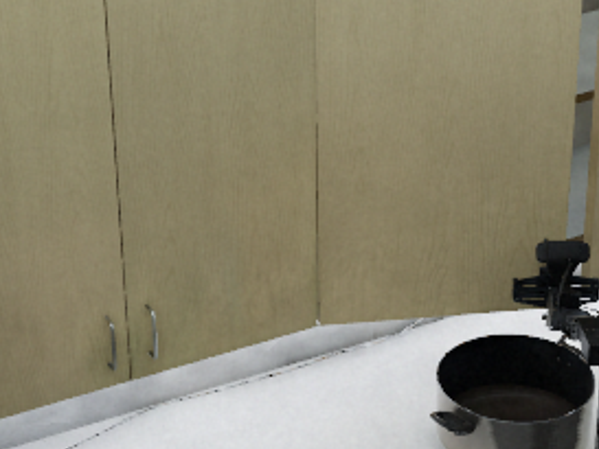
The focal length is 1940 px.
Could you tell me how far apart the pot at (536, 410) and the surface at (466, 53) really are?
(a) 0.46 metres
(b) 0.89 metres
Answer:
b
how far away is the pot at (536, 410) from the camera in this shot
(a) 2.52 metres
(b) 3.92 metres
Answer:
b
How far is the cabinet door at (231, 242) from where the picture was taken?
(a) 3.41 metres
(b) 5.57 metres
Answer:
a
